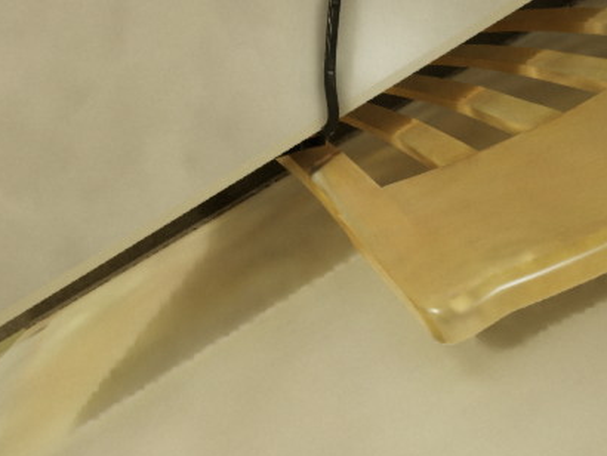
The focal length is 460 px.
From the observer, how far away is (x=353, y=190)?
0.275m

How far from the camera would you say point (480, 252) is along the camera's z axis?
20.1cm

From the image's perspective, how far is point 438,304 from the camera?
18.9 centimetres

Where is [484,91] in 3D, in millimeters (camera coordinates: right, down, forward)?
(136, -103, 343)

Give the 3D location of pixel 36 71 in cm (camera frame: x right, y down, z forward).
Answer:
(-15.0, -8.8, 25.6)

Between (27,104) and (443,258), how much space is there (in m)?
0.240

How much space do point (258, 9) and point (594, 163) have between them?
7.98 inches

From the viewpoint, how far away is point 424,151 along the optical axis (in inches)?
11.88

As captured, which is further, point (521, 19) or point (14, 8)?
point (521, 19)

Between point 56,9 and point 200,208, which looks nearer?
point 56,9

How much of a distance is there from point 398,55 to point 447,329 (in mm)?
185

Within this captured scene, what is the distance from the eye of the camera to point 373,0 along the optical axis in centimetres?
28.4

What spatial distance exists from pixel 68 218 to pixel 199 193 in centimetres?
7.8

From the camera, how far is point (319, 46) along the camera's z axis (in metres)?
0.283

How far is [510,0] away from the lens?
30.1 centimetres

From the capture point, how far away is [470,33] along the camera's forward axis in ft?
0.984

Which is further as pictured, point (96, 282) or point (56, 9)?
point (96, 282)
